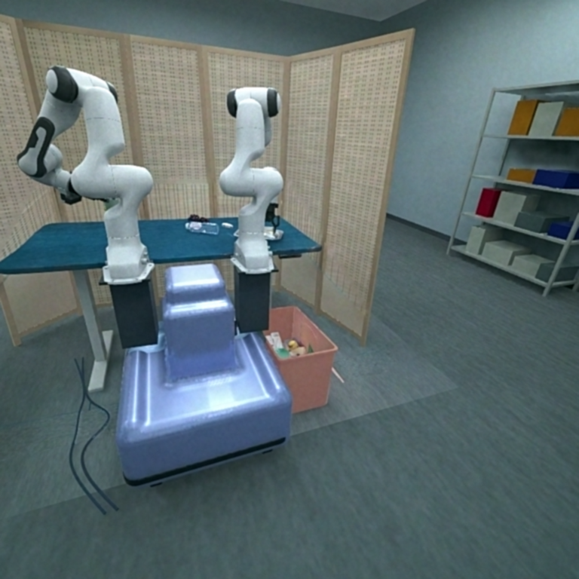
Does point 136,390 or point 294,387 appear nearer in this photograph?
point 136,390

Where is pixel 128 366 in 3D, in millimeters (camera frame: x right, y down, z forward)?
(-638, 306, 1279)

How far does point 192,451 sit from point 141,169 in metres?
1.019

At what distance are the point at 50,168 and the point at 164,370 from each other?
0.951 m

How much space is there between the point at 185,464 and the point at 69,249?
106.0 cm

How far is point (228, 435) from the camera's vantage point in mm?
1160

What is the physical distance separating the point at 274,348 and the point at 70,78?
1.373m

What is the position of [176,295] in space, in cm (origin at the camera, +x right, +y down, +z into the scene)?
(-39.3, 2.0, 112.6)

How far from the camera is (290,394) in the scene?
1.231m

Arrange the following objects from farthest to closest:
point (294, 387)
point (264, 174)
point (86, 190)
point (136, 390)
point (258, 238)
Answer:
1. point (294, 387)
2. point (258, 238)
3. point (264, 174)
4. point (136, 390)
5. point (86, 190)

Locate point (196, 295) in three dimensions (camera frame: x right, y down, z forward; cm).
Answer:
(-33.2, 2.0, 115.3)

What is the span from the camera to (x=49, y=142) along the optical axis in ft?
4.015

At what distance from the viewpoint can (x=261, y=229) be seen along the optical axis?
1.363 metres

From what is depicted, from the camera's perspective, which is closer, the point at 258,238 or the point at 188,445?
the point at 188,445

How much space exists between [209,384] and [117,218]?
69.7 centimetres

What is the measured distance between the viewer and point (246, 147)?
122.6cm

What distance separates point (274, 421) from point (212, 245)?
2.908 ft

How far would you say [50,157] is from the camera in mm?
1310

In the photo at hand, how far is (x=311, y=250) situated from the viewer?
5.517 ft

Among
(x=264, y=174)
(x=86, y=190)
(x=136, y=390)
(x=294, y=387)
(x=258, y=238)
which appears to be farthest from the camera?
(x=294, y=387)

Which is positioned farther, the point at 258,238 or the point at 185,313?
the point at 258,238

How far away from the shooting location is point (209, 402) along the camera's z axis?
45.47 inches

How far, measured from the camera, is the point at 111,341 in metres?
2.060
